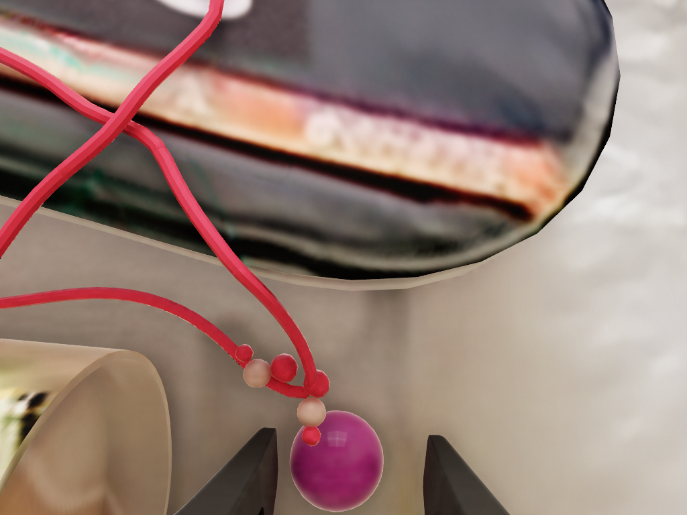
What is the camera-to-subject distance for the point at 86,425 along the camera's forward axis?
0.10m

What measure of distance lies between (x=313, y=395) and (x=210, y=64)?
5.5cm

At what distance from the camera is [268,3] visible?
7.8 centimetres

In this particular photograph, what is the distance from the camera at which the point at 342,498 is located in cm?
9.7

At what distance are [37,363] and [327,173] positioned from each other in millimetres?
53

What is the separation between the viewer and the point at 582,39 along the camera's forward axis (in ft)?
0.26

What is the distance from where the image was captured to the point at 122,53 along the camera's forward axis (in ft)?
0.24

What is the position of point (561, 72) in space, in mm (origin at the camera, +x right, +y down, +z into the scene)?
(34, -29, 78)

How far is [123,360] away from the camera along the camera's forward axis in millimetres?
94

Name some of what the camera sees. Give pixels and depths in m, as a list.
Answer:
- purple ball (321, 470): 0.096 m
- red cord (121, 119): 0.064 m

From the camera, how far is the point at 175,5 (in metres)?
0.08

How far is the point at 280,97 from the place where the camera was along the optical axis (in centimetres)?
7.3

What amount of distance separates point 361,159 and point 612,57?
0.04m

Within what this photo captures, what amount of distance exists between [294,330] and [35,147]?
4.5 centimetres

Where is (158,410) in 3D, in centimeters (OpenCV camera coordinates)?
(-4.1, 3.4, 11.0)
